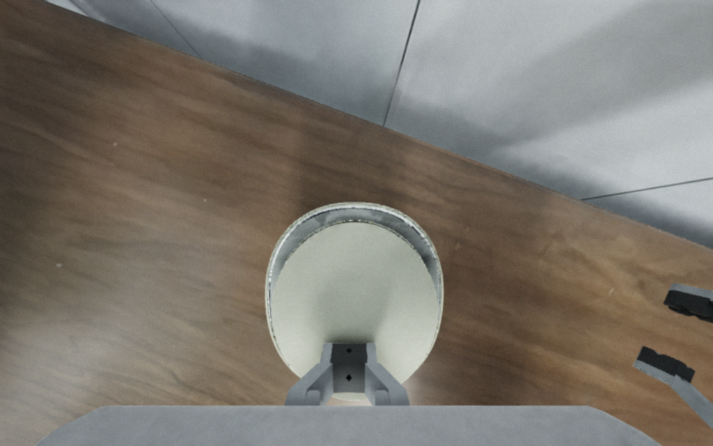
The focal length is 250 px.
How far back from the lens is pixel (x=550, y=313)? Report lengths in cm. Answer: Its depth is about 31.5 centimeters.
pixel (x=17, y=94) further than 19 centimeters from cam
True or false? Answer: True.
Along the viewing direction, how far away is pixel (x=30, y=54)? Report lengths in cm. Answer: It's about 32.1 centimeters away.
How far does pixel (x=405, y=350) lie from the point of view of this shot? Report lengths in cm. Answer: 14.6 centimeters or so.
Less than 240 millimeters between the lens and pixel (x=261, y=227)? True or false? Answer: False.
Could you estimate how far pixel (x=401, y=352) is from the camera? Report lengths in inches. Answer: Somewhere near 5.7 inches.
